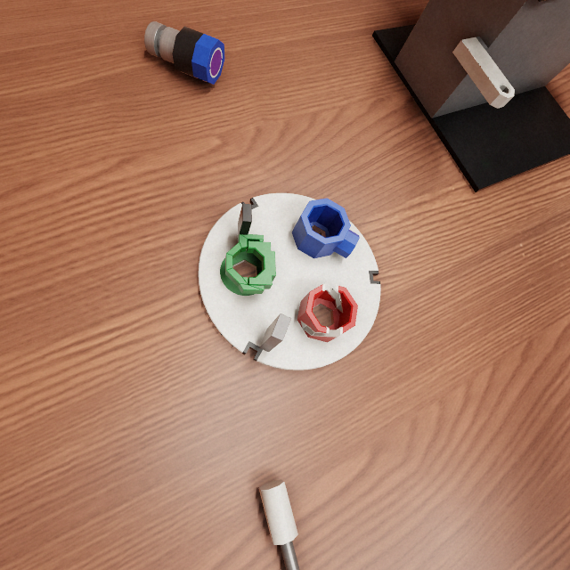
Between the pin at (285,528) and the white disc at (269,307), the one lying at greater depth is the white disc.
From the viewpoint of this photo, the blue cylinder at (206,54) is 31 cm away.
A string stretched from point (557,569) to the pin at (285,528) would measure 22 cm.
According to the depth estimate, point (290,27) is 40 cm from the camera.
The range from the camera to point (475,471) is 29 cm.
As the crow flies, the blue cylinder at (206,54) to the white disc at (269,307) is 22 cm.
